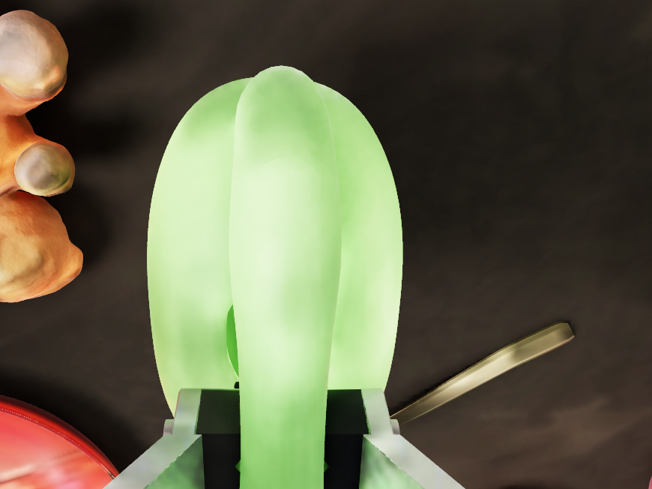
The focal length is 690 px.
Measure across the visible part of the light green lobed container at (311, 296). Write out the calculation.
True size ≈ 6.4 cm
Edge pixels: (148, 296), (400, 296)
Apparent size = 400 - 148 = 252 px
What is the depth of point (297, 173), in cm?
11.7
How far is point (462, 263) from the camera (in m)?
0.335
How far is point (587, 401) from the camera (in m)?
0.373
